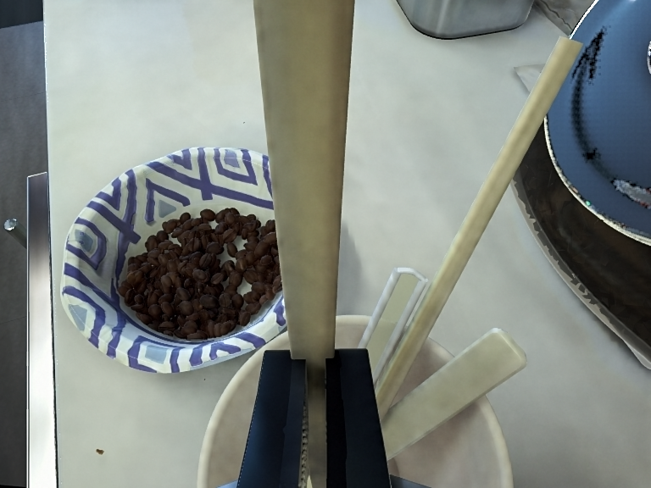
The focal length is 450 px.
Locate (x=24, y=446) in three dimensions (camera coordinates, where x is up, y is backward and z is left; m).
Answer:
(-0.464, -1.023, 0.689)

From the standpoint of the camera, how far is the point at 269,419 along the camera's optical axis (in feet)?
0.198

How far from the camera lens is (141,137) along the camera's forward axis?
35.2cm

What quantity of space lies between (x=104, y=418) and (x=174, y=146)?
0.200 meters

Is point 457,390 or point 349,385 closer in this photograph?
point 349,385

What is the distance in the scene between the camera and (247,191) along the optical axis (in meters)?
0.304

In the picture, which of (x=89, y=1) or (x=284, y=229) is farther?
(x=89, y=1)

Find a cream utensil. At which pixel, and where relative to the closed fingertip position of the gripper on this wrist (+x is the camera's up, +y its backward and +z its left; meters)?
[394,304], offset (0.008, -0.059, -0.023)

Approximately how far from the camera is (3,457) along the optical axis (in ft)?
3.319

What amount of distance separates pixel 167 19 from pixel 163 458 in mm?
393

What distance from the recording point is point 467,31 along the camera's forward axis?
16.30 inches

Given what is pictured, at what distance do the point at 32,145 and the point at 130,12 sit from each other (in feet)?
4.396

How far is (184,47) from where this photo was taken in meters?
0.412

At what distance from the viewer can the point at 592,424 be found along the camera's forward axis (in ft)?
0.792

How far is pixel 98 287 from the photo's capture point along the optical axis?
0.257m

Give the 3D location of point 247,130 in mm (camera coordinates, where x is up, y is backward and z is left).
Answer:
(90, -356, 62)

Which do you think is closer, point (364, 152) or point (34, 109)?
point (364, 152)

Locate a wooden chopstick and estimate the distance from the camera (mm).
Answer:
(482, 215), 117 mm

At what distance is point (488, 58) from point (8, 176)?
61.47 inches
